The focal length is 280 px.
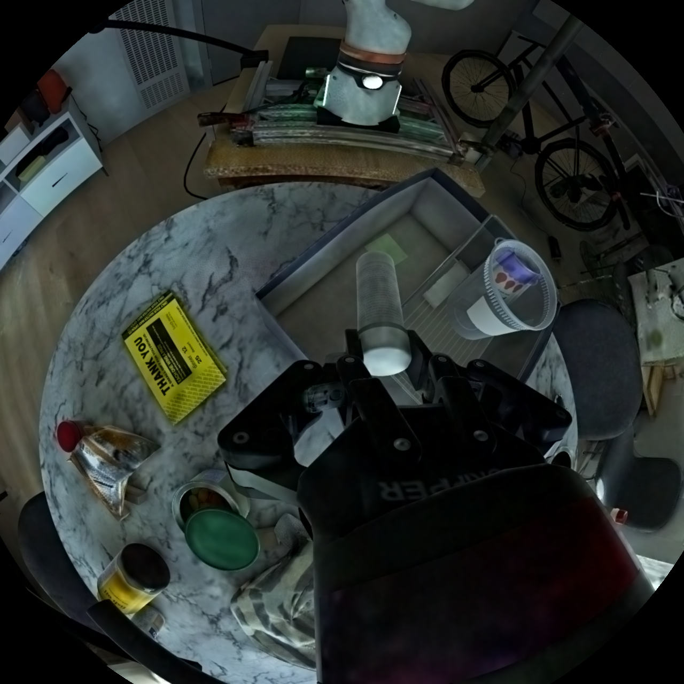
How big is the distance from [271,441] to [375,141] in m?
0.60

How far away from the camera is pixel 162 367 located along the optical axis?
319 millimetres

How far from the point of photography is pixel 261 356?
1.138 ft

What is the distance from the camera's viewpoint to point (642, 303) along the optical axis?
2.775 feet

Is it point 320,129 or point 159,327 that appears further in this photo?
point 320,129

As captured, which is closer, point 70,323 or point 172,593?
point 172,593

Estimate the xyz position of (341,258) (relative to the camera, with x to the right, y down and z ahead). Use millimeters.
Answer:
(0, -117, 378)

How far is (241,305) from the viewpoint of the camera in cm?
35.6

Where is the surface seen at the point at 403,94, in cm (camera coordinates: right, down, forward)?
(16.4, -65.5, 51.1)

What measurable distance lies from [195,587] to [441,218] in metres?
0.69

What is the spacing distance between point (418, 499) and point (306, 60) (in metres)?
1.04

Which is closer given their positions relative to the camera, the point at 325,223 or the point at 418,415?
the point at 418,415

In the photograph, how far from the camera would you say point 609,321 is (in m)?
0.49

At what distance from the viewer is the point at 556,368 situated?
0.42m

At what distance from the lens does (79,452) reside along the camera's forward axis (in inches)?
8.10

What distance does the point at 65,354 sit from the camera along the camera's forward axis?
0.958ft

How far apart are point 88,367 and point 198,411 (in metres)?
0.21
